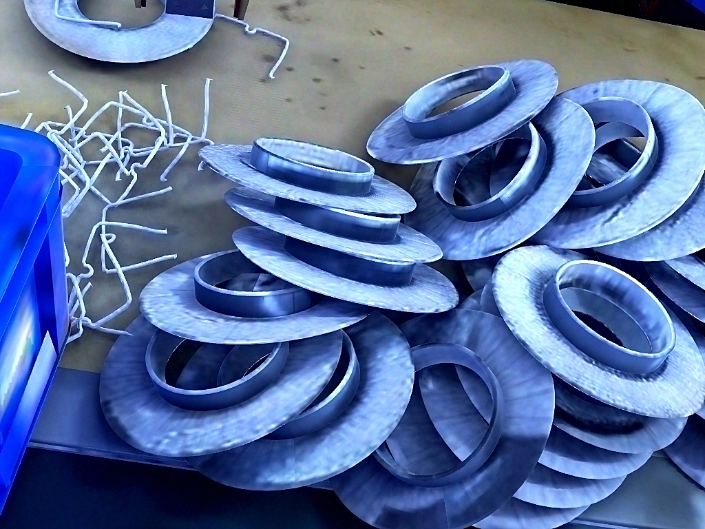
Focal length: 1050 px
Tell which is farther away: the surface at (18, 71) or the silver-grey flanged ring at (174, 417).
Probably the surface at (18, 71).
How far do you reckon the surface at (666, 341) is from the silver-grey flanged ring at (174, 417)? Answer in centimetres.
They're about 25.4 centimetres apart.
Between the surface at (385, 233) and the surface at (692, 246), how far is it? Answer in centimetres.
Straight line: 17.2 centimetres.
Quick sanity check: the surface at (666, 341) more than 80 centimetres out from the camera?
no
